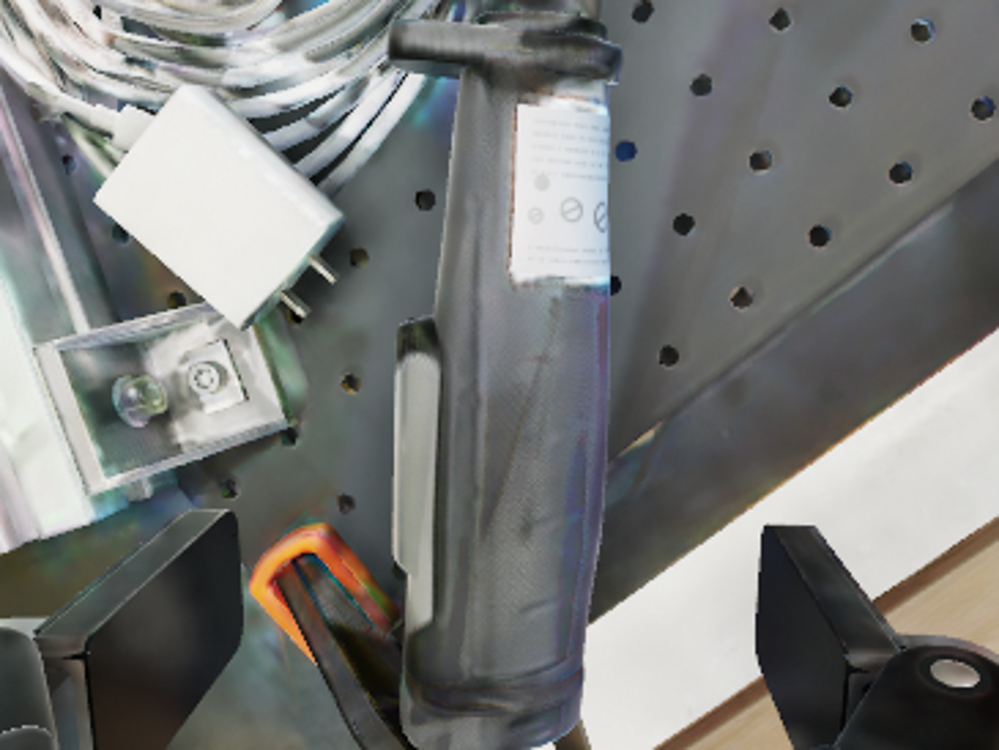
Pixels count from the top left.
The remaining forward travel before the fingers are even with the white charger is three inches.
Taken left-right from the claw, the white charger is located three inches to the left.
The gap from the gripper tips to the spot at (710,42) is around six inches.
